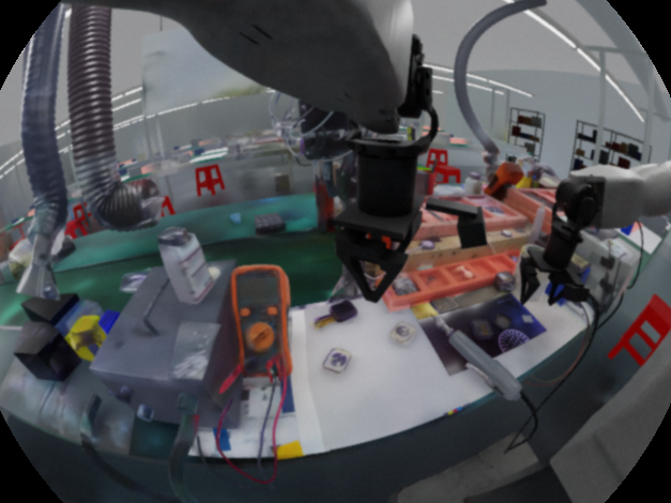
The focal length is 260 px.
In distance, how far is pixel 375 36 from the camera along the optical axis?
7.8 centimetres

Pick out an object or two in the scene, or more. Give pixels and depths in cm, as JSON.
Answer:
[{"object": "orange narrow parts tray", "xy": [436, 277], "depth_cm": 55.7}, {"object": "black block", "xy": [66, 360], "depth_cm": 28.1}, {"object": "orange multimeter", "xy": [267, 348], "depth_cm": 34.9}]

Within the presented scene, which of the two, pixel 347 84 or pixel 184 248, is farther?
pixel 184 248

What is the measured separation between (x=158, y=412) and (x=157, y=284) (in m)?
0.208

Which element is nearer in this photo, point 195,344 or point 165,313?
point 195,344

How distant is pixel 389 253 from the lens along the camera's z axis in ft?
0.752

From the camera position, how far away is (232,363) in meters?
0.321

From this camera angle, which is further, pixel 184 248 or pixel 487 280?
pixel 487 280

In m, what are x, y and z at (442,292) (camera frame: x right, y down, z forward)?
(0.223, 0.086, 0.494)

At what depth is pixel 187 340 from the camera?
0.255m

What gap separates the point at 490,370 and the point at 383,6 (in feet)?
1.432

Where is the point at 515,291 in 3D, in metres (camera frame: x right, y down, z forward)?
(0.424, 0.095, 0.493)

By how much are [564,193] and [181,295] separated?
1.996 feet

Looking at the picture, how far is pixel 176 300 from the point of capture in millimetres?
323

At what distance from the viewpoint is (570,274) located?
11.18 inches

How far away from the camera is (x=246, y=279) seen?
37.3 cm

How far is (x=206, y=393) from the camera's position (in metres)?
0.224

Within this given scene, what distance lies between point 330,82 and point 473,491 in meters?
0.980
